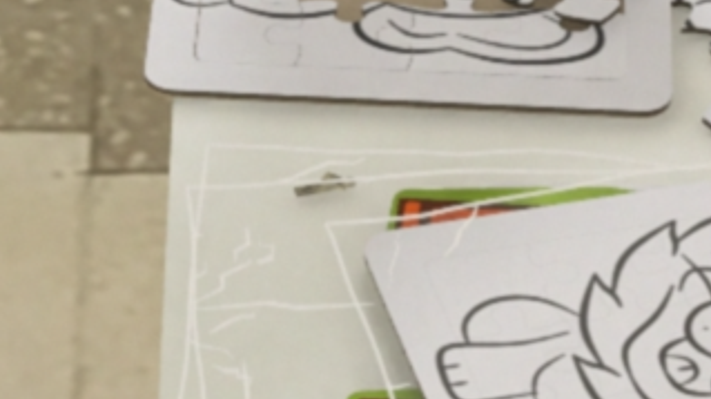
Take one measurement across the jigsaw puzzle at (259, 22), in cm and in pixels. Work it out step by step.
Actual size ≈ 2.5 cm
Edges: (198, 19), (300, 25)
Apparent size = √((300 − 198)² + (25 − 19)²) = 102 px
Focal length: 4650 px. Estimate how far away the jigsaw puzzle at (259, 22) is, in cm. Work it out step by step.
Distance from the camera = focal length × actual size ÷ apparent size = 4650 × 2.5 ÷ 102 = 114.0 cm
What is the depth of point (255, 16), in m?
1.157
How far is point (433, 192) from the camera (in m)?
1.088
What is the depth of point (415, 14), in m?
1.159
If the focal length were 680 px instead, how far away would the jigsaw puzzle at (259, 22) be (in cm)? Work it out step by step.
Distance from the camera = focal length × actual size ÷ apparent size = 680 × 2.5 ÷ 102 = 16.7 cm
